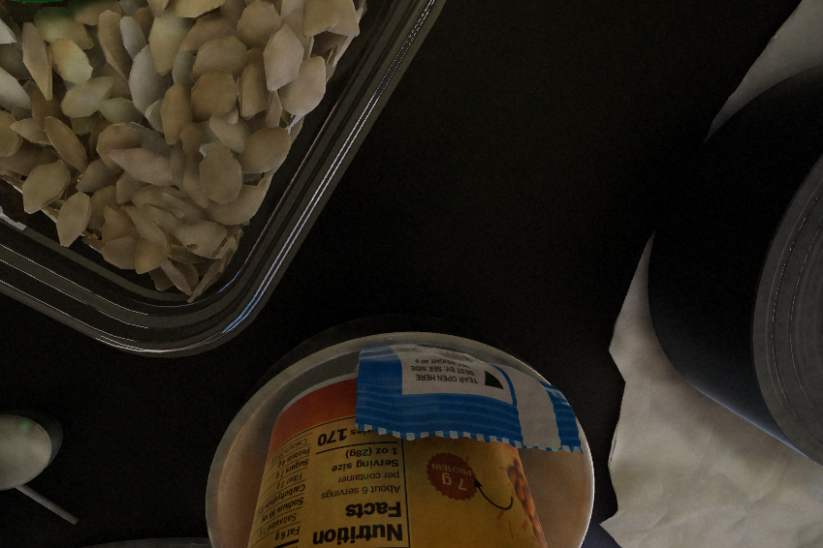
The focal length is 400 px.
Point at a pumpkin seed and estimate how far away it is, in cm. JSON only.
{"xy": [219, 211], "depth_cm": 11.2}
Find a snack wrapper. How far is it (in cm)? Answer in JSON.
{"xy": [393, 376], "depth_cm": 9.0}
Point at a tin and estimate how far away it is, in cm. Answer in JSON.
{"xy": [338, 545], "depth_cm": 8.4}
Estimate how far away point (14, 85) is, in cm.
11.0
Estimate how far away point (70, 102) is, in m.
0.108
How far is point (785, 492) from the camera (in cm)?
20.6
